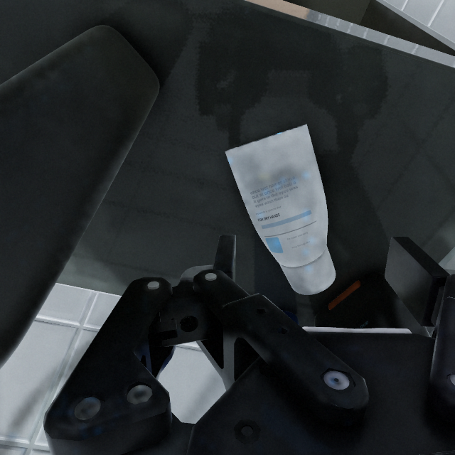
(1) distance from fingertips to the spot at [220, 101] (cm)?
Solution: 8.2
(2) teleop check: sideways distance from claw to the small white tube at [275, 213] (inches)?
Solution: left 0.5
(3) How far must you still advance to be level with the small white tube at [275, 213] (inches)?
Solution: 1.0
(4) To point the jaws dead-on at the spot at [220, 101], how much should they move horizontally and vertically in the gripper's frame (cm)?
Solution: left 4.2; up 6.6
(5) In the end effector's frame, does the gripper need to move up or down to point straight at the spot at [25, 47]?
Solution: up
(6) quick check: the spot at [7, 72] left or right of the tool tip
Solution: left
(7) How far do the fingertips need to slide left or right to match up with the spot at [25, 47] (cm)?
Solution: left 12.9
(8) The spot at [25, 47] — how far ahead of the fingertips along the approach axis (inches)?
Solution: 0.7
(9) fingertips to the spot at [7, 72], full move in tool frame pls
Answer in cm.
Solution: left 14.2; up 7.9; forward 2.1
